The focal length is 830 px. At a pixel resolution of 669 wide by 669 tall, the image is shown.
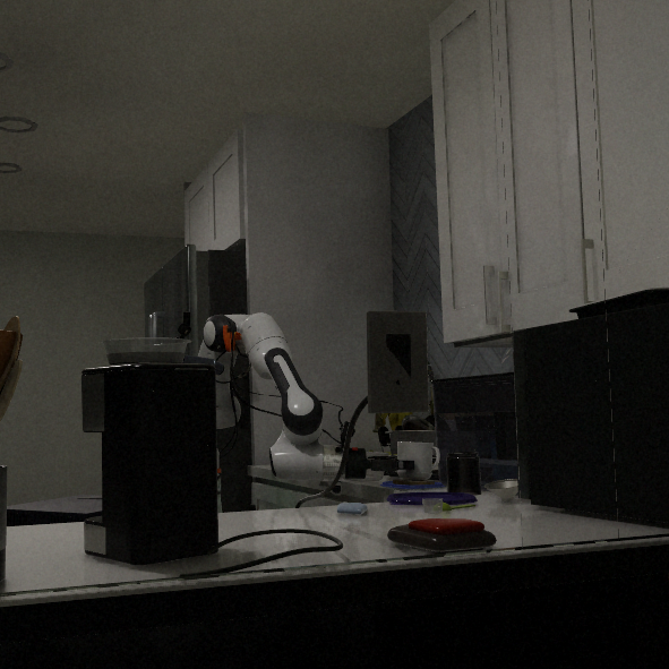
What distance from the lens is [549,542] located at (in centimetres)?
114.4

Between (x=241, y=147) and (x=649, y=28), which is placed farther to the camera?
(x=241, y=147)

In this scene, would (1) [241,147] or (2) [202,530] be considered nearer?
(2) [202,530]

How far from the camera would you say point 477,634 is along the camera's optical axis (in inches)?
41.34

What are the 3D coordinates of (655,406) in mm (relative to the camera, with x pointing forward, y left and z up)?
(1276, -474, -109)

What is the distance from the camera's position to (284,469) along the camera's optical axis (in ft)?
6.480

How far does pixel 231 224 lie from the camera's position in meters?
3.306

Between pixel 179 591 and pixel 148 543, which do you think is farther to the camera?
pixel 148 543

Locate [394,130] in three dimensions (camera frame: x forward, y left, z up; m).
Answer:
(3.378, -0.234, 0.813)

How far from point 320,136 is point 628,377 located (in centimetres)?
219.2

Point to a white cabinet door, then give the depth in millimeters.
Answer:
[455,148], 2318 millimeters

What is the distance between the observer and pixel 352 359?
10.696 feet

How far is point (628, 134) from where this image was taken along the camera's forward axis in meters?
1.722

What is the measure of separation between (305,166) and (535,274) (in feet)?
4.838

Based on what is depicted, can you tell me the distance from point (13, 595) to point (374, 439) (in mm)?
2491

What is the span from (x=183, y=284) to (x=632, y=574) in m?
2.295

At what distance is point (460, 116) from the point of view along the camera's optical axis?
229.8 centimetres

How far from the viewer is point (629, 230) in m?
1.715
